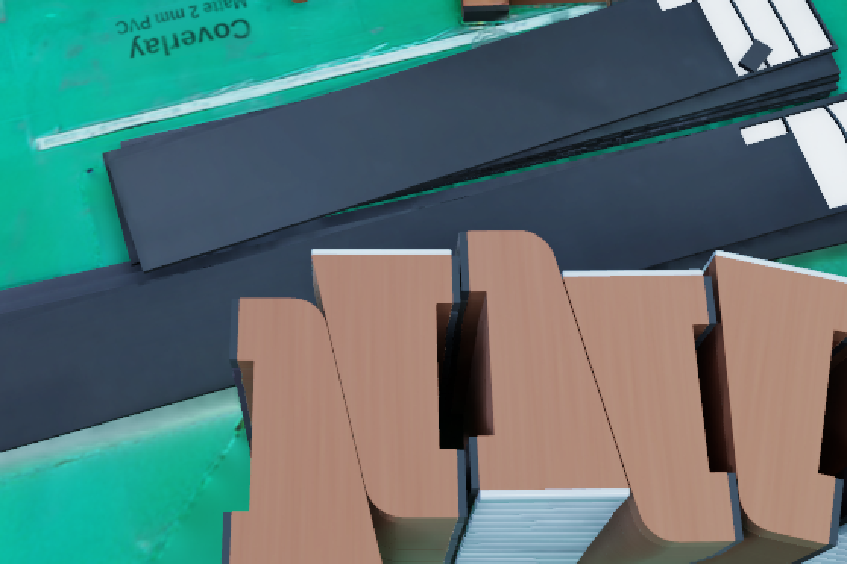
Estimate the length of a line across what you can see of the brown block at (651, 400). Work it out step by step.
True size ≈ 15.6 cm
Opposite edges: (635, 270), (669, 546)
Apparent size = √((669 - 635)² + (546 - 270)²) = 278 px
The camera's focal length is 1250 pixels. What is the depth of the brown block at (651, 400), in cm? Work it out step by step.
Distance = focal length · true size / apparent size = 1250 · 15.6 / 278 = 70.1 cm
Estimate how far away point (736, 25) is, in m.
1.006
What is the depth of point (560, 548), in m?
0.781
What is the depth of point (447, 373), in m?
0.816
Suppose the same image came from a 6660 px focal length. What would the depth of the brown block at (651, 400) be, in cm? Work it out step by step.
Distance = focal length · true size / apparent size = 6660 · 15.6 / 278 = 373.7 cm
